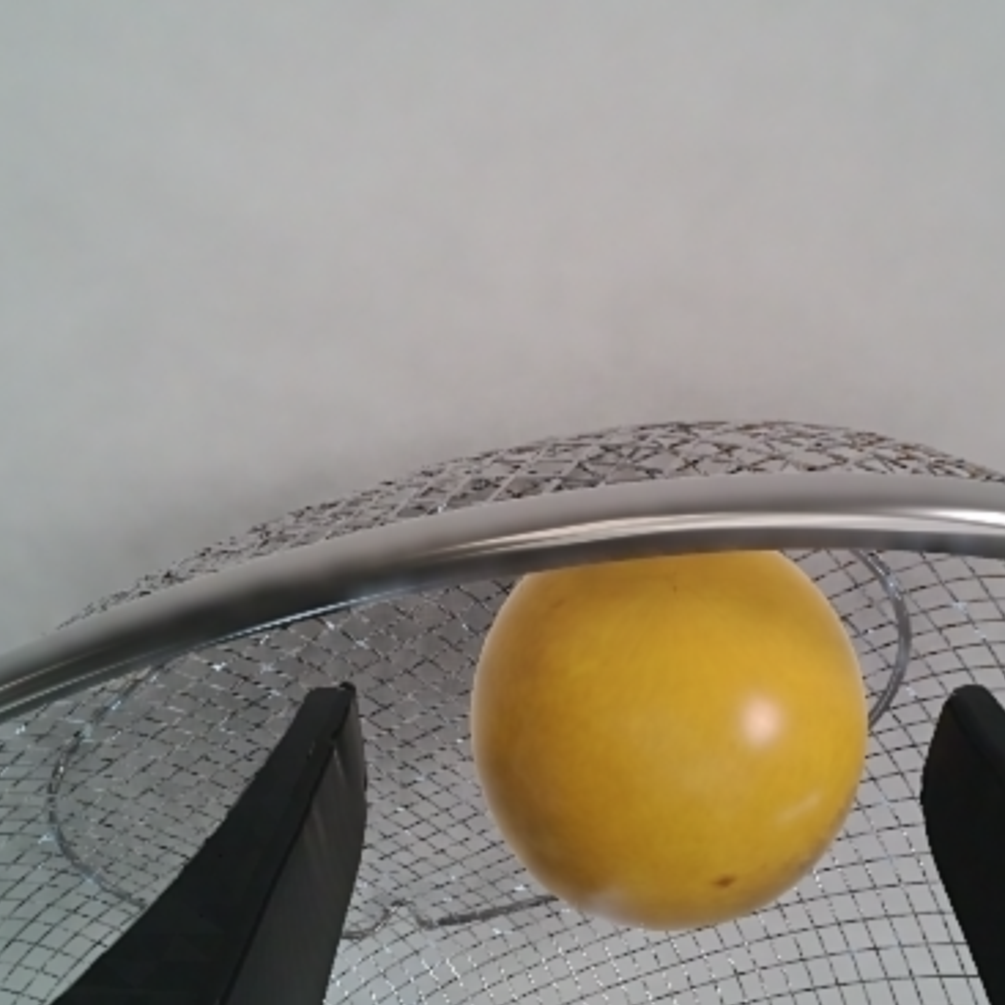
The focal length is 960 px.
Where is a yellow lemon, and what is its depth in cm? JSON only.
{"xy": [735, 779], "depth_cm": 11.5}
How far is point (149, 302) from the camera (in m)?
0.14
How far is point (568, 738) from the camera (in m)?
0.12
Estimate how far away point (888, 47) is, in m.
0.12
